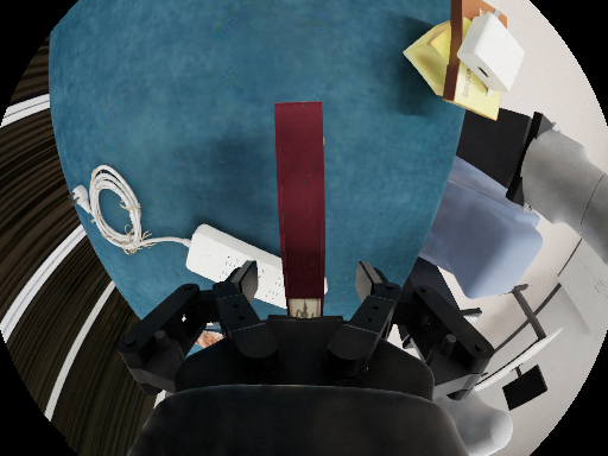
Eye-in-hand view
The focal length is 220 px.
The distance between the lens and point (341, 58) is 19 cm.
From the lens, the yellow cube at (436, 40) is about 12 cm away.
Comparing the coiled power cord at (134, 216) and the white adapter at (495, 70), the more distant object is the coiled power cord.
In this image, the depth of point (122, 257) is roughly 37 cm.
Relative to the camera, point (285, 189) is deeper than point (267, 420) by 10 cm.
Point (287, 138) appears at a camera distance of 10 cm.
